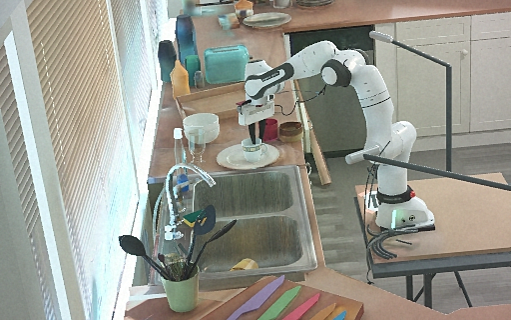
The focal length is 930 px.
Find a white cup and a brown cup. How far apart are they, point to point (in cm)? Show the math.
White cup: at (249, 148), depth ≈ 385.2 cm
Brown cup: at (295, 131), depth ≈ 403.0 cm
Difference in the image plane ≈ 21.6 cm
Depth difference = 403.0 − 385.2 = 17.8 cm
Distance = √(difference in the image plane² + depth difference²) = √(21.6² + 17.8²) = 28.0 cm
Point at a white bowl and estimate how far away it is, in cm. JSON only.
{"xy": [212, 123], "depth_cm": 408.1}
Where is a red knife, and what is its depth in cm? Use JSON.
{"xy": [300, 311], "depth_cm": 280.1}
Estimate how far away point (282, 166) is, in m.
3.843
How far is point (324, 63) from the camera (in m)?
3.435
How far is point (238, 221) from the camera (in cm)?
346.3
